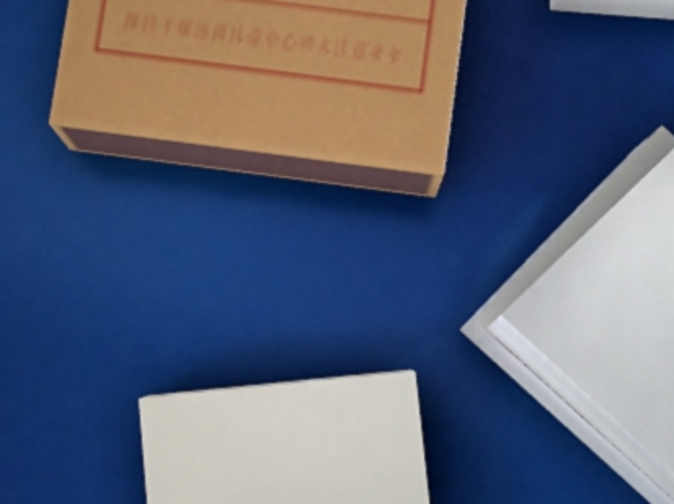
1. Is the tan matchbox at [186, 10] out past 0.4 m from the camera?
no
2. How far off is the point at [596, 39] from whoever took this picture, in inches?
That's 7.7 in.
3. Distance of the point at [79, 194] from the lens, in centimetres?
19.1 cm or so.
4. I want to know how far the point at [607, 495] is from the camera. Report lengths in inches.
Roughly 7.3 in.
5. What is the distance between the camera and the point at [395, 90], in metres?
About 0.178 m.
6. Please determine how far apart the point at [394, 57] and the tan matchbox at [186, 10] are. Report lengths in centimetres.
Straight line: 2.7 cm.
